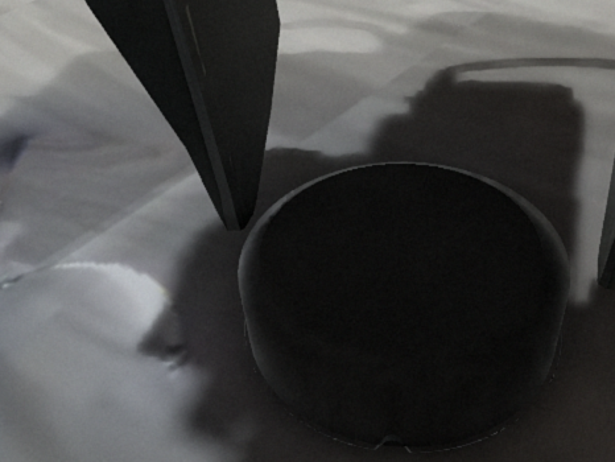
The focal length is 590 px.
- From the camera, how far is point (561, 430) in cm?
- 14.3 centimeters
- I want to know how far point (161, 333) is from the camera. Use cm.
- 17.5 centimeters
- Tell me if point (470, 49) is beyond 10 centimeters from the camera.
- Yep
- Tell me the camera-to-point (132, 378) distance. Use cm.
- 16.4 centimeters
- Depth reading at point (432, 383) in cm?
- 12.8 centimeters
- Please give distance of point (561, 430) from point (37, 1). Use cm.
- 43.5 centimeters
